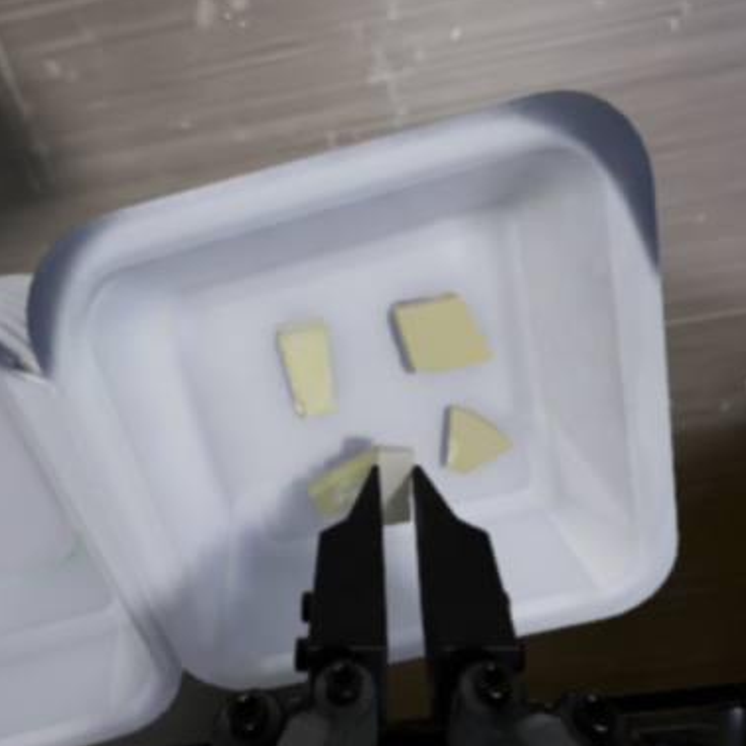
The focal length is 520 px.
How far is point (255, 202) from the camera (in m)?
0.121
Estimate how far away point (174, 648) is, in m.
0.168
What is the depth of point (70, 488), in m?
0.144
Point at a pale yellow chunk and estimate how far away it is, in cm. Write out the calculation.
Location: (470, 447)
Edges: (448, 438), (510, 443)
Size in the image = sqrt((510 - 448)^2 + (443 - 438)^2) = 62 px
True size ≈ 2.3 cm
Distance from the camera = focal length * true size / size in the image = 520 * 2.3 / 62 = 19.3 cm
